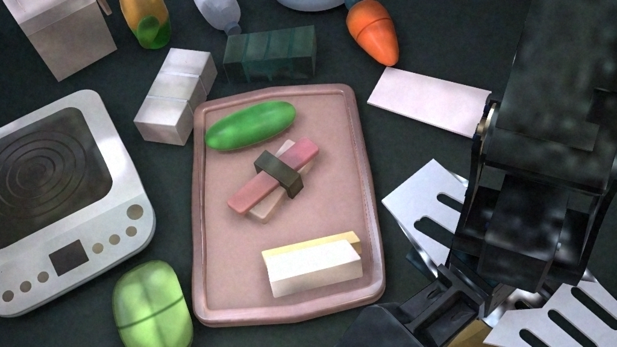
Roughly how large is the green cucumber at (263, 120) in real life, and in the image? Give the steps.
True size ~ 8.5 cm
Opposite edges: (205, 142), (295, 109)
Size in the image = sqrt((295 - 205)**2 + (142 - 109)**2) = 96 px
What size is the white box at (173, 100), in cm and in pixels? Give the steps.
True size ~ 9.8 cm
Opposite edges: (154, 141), (198, 50)
Size in the image = sqrt((198 - 154)**2 + (141 - 50)**2) = 101 px
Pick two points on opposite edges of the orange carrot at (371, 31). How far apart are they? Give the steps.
True size ~ 4.1 cm
Opposite edges: (353, 36), (394, 26)
Size in the image = sqrt((394 - 353)**2 + (36 - 26)**2) = 42 px
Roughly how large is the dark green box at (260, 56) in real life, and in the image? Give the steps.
True size ~ 9.2 cm
Opposite edges: (222, 61), (316, 50)
Size in the image = sqrt((316 - 222)**2 + (61 - 50)**2) = 95 px
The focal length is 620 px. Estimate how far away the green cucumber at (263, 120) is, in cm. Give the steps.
Distance from the camera = focal length * true size / size in the image = 620 * 8.5 / 96 = 54.9 cm
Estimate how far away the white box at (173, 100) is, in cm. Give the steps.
Distance from the camera = focal length * true size / size in the image = 620 * 9.8 / 101 = 60.2 cm
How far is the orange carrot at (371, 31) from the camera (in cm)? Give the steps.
Distance from the camera = focal length * true size / size in the image = 620 * 4.1 / 42 = 60.5 cm
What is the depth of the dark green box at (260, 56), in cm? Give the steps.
Distance from the camera = focal length * true size / size in the image = 620 * 9.2 / 95 = 60.0 cm
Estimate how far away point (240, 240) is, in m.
0.512
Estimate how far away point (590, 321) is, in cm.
31.8
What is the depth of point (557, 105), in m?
0.231
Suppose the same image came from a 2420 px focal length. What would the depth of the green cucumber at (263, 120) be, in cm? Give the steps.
Distance from the camera = focal length * true size / size in the image = 2420 * 8.5 / 96 = 214.3 cm
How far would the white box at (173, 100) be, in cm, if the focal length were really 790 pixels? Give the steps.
Distance from the camera = focal length * true size / size in the image = 790 * 9.8 / 101 = 76.7 cm
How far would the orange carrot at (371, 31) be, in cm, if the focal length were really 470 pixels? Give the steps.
Distance from the camera = focal length * true size / size in the image = 470 * 4.1 / 42 = 45.9 cm
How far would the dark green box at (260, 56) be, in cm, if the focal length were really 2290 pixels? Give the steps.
Distance from the camera = focal length * true size / size in the image = 2290 * 9.2 / 95 = 221.8 cm
